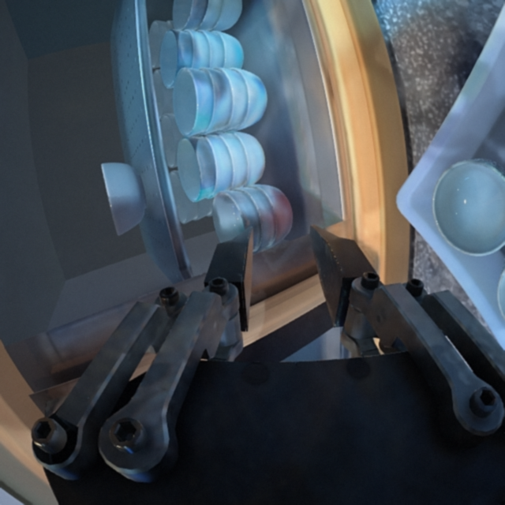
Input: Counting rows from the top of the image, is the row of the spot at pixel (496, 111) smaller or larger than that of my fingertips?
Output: smaller
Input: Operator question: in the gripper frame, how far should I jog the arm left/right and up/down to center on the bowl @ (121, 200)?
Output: 19.5 cm to the left; 3.2 cm down
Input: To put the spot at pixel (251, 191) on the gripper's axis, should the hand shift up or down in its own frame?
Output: down
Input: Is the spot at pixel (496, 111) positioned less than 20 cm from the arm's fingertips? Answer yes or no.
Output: no
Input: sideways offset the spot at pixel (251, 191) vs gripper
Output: 2.7 cm to the left
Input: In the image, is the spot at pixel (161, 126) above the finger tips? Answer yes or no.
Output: yes
